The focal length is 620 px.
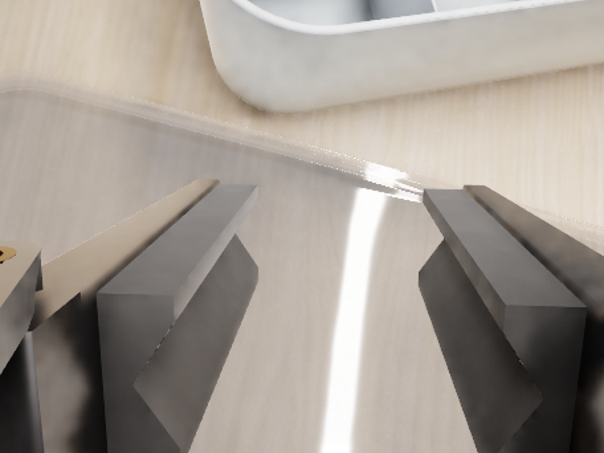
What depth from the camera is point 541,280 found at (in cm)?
6.5

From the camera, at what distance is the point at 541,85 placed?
28.2cm

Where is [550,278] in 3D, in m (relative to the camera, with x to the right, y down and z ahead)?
(0.026, 0.006, 0.065)

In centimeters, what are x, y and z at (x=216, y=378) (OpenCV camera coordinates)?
(-1.1, 2.0, 8.2)

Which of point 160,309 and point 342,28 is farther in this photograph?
point 342,28

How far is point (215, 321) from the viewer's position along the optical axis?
0.292ft

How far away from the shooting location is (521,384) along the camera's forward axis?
0.212ft

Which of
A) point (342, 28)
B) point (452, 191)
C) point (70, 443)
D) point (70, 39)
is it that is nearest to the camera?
point (70, 443)

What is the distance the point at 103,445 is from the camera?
6.3cm

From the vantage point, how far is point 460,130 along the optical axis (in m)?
0.271

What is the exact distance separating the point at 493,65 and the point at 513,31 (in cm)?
3.5

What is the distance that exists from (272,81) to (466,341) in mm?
154

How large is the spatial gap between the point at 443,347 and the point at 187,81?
7.62 inches

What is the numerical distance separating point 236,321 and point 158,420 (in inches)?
1.37

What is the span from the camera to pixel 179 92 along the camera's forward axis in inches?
9.97

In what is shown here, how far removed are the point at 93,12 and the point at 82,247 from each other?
212 mm

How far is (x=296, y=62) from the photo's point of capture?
0.200m

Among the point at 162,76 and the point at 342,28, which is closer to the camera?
the point at 342,28

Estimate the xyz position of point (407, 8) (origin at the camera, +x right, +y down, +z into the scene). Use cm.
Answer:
(4.0, -8.2, 23.2)

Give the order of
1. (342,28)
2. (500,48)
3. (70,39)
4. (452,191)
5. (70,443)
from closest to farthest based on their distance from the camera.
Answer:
(70,443), (452,191), (342,28), (500,48), (70,39)

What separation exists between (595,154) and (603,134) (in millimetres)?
11

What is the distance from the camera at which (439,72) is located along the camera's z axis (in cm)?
23.8
